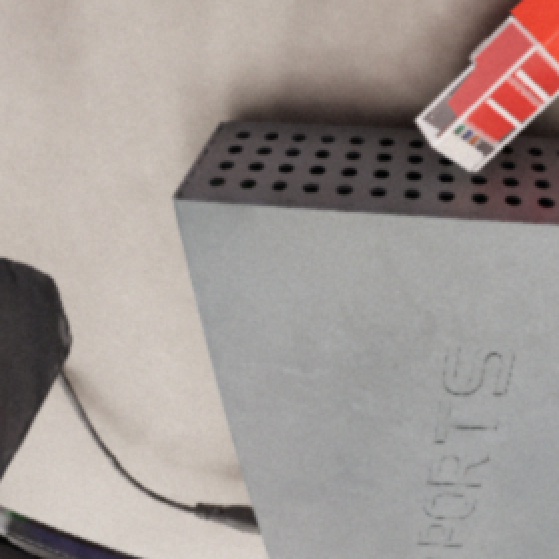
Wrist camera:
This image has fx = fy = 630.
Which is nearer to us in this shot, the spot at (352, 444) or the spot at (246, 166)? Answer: the spot at (246, 166)
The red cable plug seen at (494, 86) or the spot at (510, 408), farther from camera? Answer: the spot at (510, 408)
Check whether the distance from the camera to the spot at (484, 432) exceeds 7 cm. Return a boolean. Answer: true
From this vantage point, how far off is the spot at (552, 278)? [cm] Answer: about 8.8 cm
